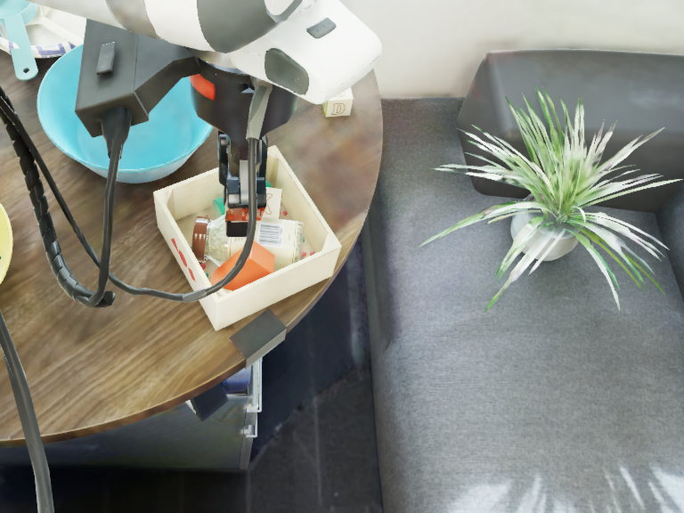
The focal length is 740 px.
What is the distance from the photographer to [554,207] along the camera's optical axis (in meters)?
1.476

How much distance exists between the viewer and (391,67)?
1.767 meters

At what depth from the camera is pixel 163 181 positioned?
782mm

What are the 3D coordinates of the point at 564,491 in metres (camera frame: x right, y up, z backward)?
(0.400, -0.423, -1.333)

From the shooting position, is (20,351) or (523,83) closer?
(20,351)

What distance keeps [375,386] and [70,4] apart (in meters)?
1.339

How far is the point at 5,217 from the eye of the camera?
0.659 metres

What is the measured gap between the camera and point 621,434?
55.32 inches

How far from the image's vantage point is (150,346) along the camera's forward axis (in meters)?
0.693

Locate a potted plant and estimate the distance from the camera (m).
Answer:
(561, 226), 1.495 m

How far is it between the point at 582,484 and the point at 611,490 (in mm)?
58

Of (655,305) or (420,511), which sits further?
(655,305)

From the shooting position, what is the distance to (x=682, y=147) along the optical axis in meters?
1.529

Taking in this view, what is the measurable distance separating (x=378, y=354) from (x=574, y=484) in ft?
1.537

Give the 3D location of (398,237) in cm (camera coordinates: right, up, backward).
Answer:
(11.9, 4.0, -155.3)

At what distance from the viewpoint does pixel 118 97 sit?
16.59 inches

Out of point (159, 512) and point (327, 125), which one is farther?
point (159, 512)

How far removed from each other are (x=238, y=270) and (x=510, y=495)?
1040 mm
